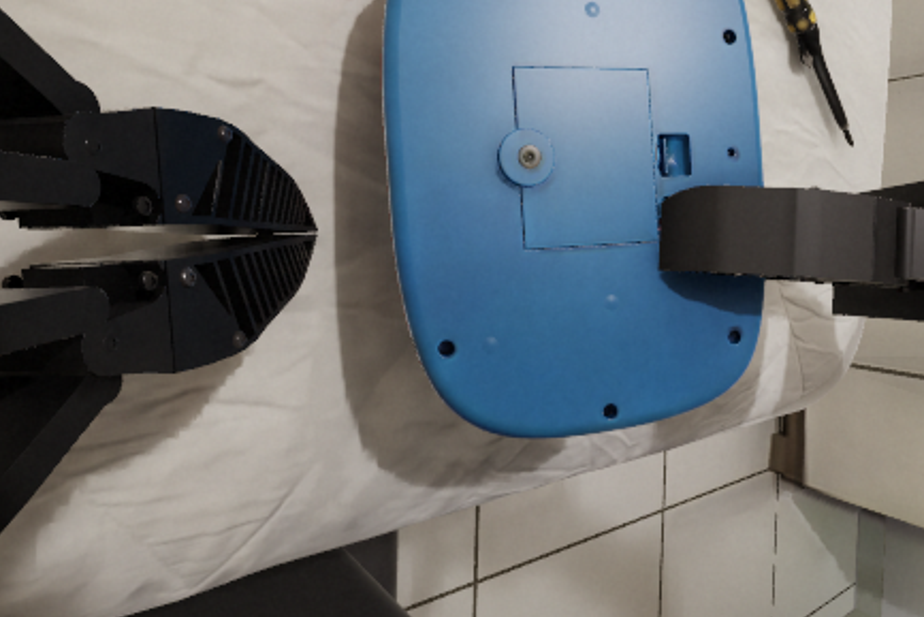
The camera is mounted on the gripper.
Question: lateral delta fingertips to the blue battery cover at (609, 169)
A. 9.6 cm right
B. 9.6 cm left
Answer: A.

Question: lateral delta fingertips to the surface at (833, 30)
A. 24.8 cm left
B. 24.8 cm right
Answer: B.

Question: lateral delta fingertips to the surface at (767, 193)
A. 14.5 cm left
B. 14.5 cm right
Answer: B.

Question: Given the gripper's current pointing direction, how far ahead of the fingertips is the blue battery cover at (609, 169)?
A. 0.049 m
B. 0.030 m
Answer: B.

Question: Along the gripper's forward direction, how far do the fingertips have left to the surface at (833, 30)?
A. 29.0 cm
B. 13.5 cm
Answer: A.

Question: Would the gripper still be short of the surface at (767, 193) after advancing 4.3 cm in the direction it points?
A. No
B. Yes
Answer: A.

